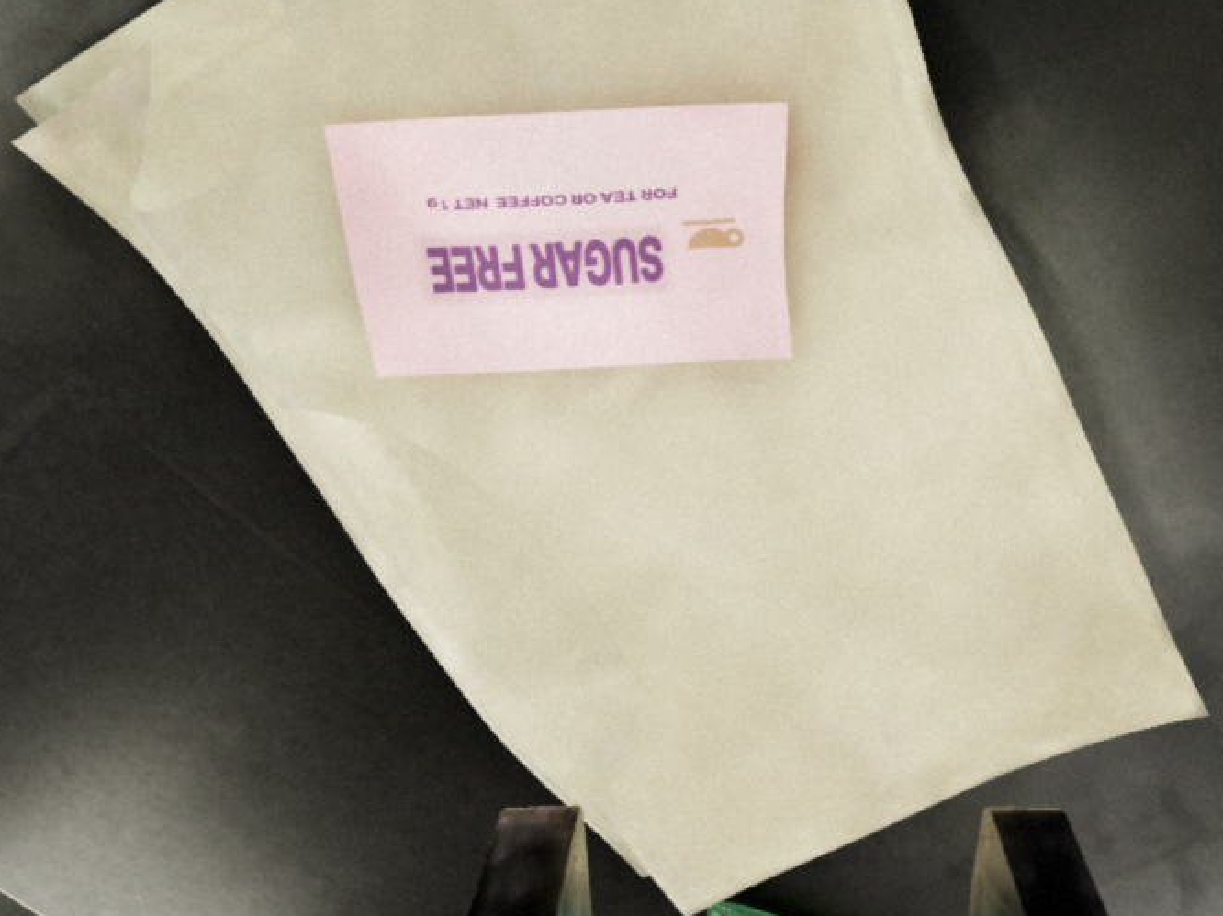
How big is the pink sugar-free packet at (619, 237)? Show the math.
Actual span ≈ 6.1 cm
Edges: (349, 251), (783, 229)
Span in pixels = √((783 - 349)² + (251 - 229)²) = 435 px
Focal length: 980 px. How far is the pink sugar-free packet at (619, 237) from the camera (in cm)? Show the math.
Distance = focal length · actual span / span in pixels = 980 · 6.1 / 435 = 13.7 cm
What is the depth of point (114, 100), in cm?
12.9
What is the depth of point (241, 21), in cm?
12.7
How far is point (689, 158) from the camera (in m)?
0.133
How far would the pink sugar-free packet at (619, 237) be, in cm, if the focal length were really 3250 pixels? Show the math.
Distance = focal length · actual span / span in pixels = 3250 · 6.1 / 435 = 45.6 cm
